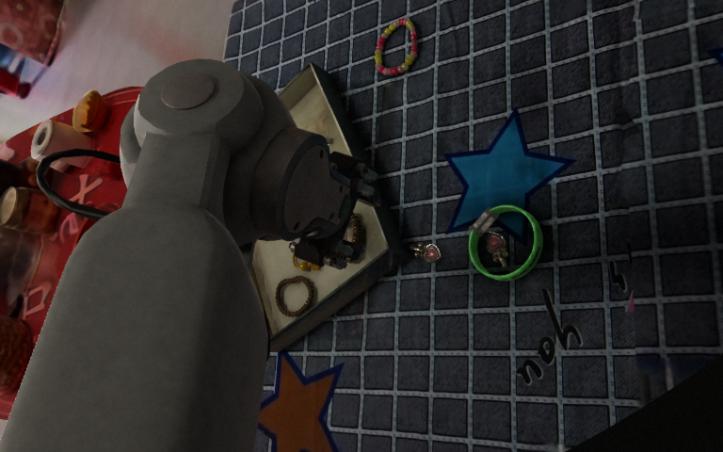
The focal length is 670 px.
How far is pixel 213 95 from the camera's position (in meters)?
0.32

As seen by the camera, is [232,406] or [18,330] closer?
[232,406]

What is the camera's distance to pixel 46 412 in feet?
0.75

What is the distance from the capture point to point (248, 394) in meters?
0.28

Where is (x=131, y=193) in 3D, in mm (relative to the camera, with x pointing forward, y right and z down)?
(293, -101, -14)

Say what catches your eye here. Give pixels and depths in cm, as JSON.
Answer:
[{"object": "green bangle", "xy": [487, 222], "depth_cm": 63.3}, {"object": "pink yellow bead bracelet", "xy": [378, 56], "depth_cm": 78.5}, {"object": "pink heart earring", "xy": [426, 250], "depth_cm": 67.9}]

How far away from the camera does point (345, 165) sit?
53.3 cm

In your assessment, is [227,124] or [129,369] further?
[227,124]

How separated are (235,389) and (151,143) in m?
0.12

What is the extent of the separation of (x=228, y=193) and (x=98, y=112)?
3.935 ft

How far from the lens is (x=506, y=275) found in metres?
0.60

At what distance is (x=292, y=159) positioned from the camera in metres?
0.32

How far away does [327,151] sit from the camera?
353mm

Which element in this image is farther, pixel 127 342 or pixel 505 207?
pixel 505 207

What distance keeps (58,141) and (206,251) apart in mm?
1279

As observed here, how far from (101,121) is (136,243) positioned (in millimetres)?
1258

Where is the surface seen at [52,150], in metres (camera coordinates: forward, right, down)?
(1.399, -0.647, -0.158)

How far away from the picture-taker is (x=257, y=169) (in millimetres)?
322
